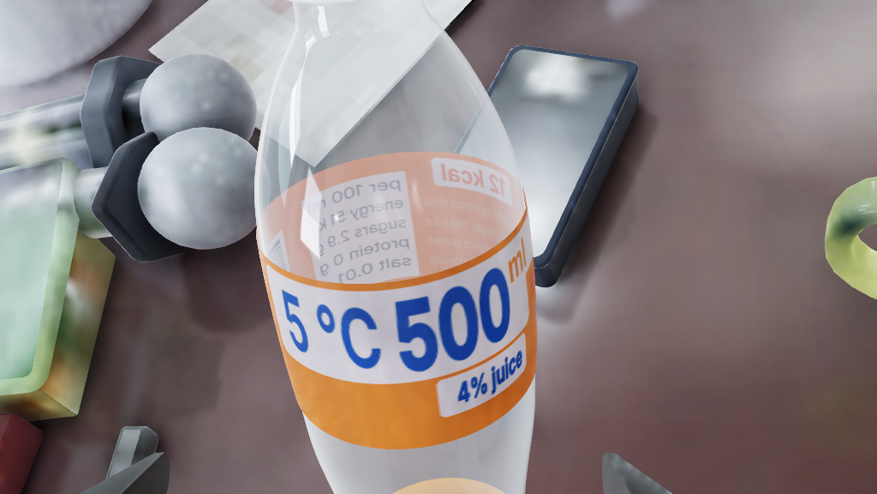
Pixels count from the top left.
Input: Please state the horizontal and vertical adjustment that aligns the gripper's axis with the grey ball-ended rod at (210, 179).
Output: Left by 8.6 centimeters / up by 1.0 centimeters.
Input: gripper pushed 40 centimeters where it points... still short of the grey ball-ended rod at (210, 179)? Yes or no?
Output: No.
Input: Do you know how far the fingertips are from point (575, 119)?
Output: 25.4 centimeters.
